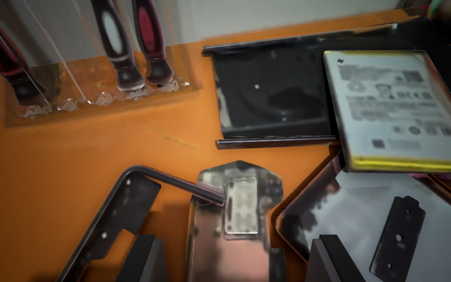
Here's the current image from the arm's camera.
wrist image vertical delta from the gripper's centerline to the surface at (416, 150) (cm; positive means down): -2.8
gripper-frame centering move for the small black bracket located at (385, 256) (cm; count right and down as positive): 7.0, 1.1
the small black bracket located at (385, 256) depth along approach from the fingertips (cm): 1.3
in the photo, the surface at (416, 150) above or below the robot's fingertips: above
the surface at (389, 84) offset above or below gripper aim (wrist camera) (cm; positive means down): -5.6
